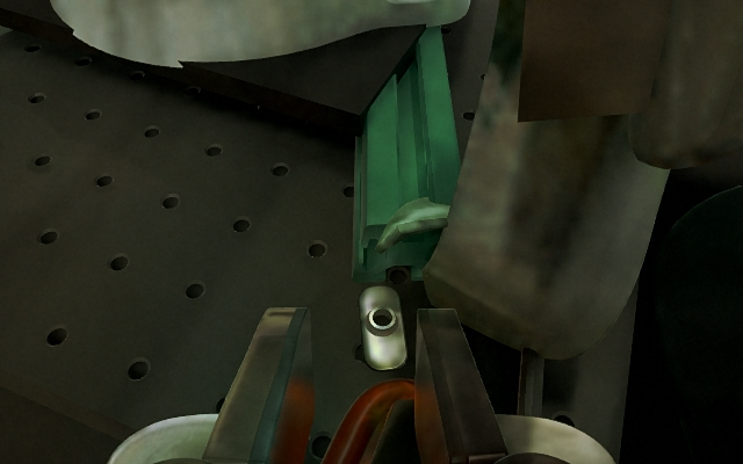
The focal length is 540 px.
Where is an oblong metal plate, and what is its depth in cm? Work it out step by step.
Position in the image: (387, 357)
Edges: (359, 330), (403, 326)
Size in the image = sqrt((403 - 359)^2 + (330 - 326)^2) = 44 px
Actual size ≈ 1.2 cm
Depth = focal length * actual size / size in the image = 540 * 1.2 / 44 = 14.7 cm
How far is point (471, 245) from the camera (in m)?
0.114
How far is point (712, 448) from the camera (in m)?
0.132
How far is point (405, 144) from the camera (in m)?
0.162
